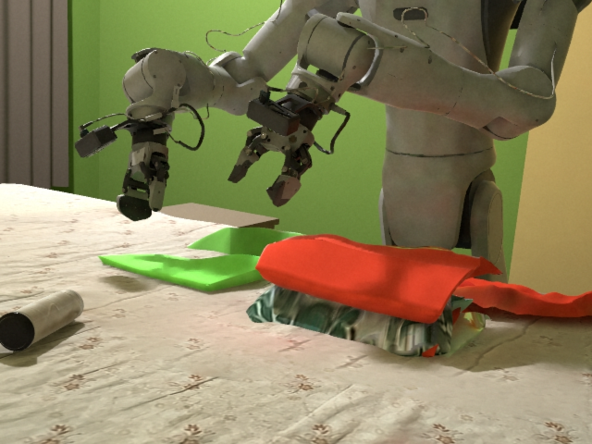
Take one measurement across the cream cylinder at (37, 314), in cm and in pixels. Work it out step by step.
True span ≈ 3.8 cm
Edge pixels: (32, 303), (48, 334)
Apparent span = √((48 - 32)² + (334 - 303)²) = 35 px
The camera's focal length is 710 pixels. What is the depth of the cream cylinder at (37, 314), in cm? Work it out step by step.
Distance = focal length · true span / apparent span = 710 · 3.8 / 35 = 77.1 cm
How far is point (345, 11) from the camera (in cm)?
150.4
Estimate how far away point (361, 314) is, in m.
0.885
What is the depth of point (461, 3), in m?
1.256
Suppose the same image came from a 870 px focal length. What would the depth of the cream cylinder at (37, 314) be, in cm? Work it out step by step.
Distance = focal length · true span / apparent span = 870 · 3.8 / 35 = 94.5 cm
